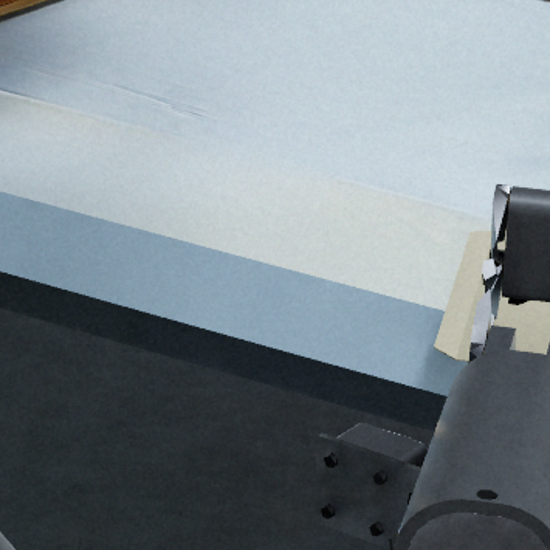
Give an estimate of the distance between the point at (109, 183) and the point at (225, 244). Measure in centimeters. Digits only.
6
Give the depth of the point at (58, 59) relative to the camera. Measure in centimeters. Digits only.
135
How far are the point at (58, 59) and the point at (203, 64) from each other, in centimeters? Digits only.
5
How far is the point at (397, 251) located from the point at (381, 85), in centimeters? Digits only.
15
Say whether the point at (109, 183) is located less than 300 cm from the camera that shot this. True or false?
true
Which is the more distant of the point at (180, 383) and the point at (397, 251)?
point at (180, 383)
